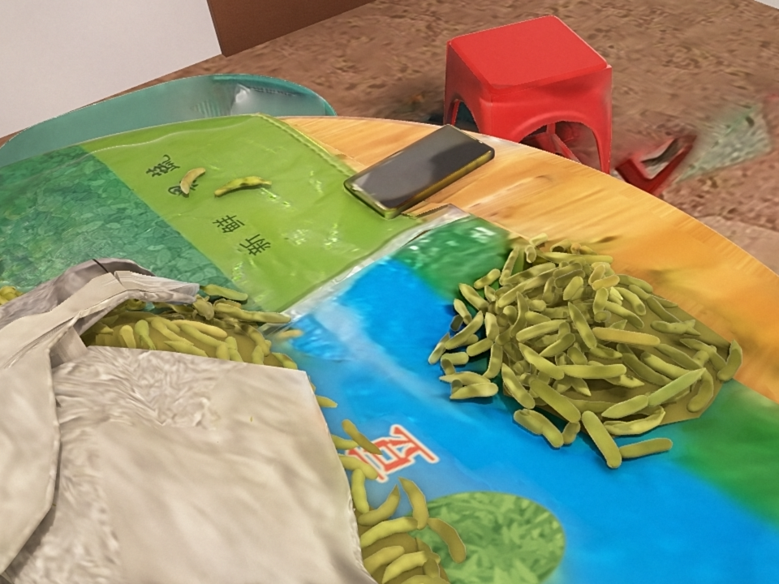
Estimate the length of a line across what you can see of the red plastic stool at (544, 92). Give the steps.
True span: about 37.4 cm
Edge pixels: (444, 88), (611, 96)
Span in the image = sqrt((611 - 444)^2 + (96 - 88)^2) = 167 px
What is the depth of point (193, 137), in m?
0.89
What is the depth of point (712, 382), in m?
0.58
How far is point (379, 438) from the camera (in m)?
0.57
